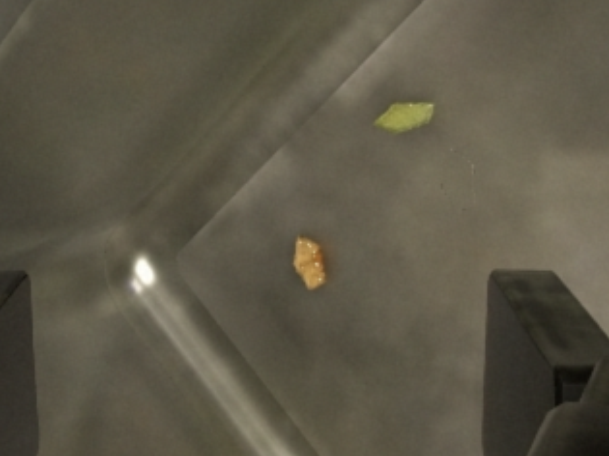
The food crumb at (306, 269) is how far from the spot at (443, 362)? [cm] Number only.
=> 5.9
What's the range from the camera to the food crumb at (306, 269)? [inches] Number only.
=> 18.3
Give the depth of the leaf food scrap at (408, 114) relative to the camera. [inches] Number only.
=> 16.9
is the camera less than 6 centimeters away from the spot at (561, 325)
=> no
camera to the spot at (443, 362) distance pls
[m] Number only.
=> 0.449
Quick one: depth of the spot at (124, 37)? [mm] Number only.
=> 336
